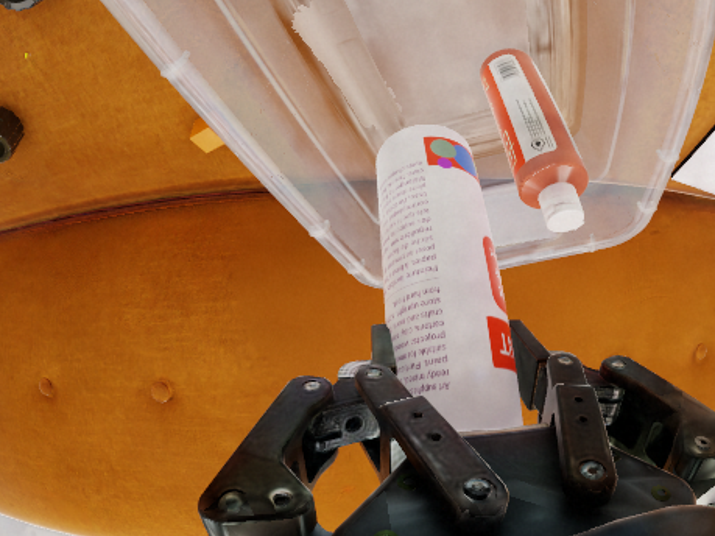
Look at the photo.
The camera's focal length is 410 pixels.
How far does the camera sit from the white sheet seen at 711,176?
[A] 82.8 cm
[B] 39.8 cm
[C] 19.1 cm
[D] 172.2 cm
B

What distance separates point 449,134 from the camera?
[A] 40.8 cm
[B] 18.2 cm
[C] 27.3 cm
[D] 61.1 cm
B

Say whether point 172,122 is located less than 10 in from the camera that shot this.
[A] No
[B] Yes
A

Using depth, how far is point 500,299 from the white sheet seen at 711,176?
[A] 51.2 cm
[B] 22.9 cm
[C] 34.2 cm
A

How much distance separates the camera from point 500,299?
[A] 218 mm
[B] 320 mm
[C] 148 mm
C

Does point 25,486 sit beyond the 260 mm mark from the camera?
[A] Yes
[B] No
A

